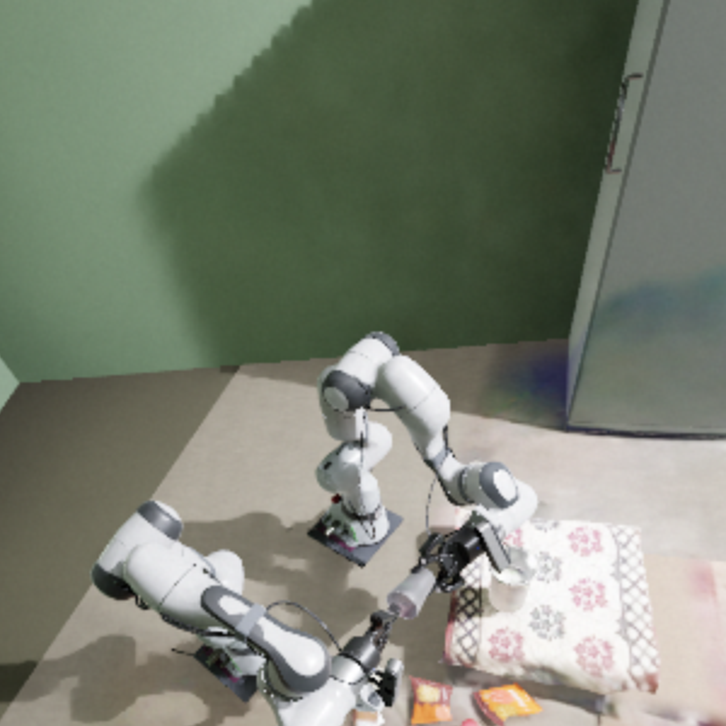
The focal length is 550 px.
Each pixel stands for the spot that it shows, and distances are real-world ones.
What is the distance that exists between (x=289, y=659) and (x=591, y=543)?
110.0 centimetres

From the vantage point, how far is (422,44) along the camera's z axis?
2.02 meters

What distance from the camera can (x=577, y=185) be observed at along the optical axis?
223.5cm

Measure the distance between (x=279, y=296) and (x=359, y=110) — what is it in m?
0.74

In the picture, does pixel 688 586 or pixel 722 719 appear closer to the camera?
pixel 722 719

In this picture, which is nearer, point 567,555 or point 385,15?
point 567,555

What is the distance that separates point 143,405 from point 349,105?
150.4 centimetres

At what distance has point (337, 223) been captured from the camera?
2.34m

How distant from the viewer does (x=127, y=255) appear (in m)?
2.46

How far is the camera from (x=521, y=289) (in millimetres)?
2466

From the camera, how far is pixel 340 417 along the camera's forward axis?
1.42 meters

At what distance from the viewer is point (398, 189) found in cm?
226.4

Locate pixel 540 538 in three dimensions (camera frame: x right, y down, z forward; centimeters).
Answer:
(50.6, 53.8, 162.6)

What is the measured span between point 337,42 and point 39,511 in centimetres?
201.1

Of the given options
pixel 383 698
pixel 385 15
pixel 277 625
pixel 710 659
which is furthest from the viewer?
pixel 385 15

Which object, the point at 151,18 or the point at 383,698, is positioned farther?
the point at 151,18

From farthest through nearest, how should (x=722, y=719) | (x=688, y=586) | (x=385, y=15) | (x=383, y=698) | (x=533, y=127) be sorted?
1. (x=533, y=127)
2. (x=385, y=15)
3. (x=688, y=586)
4. (x=722, y=719)
5. (x=383, y=698)

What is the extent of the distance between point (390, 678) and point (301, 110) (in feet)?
6.04

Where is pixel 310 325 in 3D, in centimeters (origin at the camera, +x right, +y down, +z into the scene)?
(-26.3, -11.0, 261.6)

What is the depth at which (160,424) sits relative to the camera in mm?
2492

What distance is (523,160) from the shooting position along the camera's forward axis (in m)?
2.20

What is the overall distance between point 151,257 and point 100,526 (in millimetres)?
1160

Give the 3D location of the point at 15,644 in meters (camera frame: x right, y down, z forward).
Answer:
(-1.250, 0.999, 1.620)
